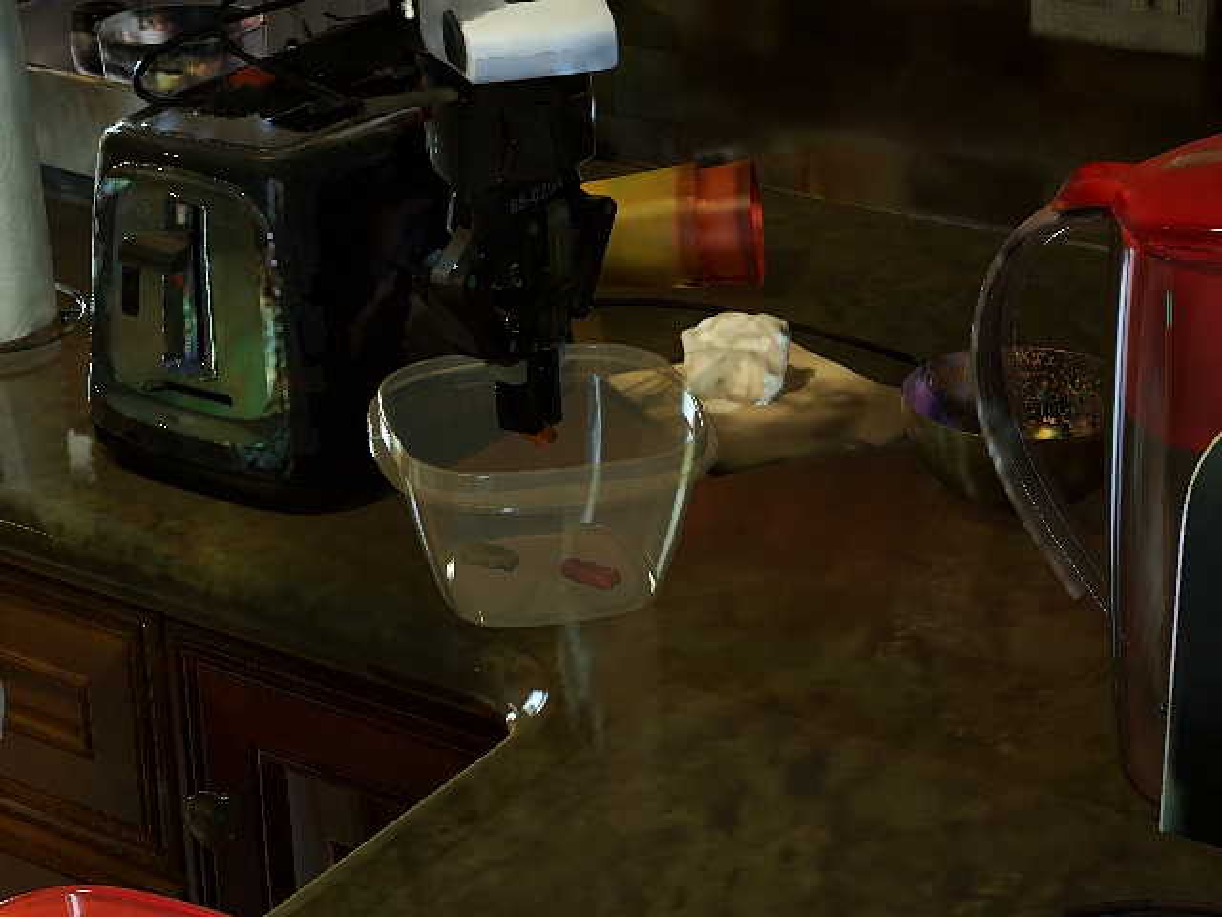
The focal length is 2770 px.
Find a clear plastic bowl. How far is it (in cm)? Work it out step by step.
Location: (556, 558)
Edges: (406, 499), (709, 469)
Span in the image = sqrt((709 - 406)^2 + (499 - 469)^2) = 304 px
Physical span ≈ 13.8 cm
Distance = focal length * physical span / span in the image = 2770 * 13.8 / 304 = 125.7 cm
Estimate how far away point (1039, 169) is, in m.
1.74
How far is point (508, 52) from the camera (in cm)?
112.3
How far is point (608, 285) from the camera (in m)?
1.68
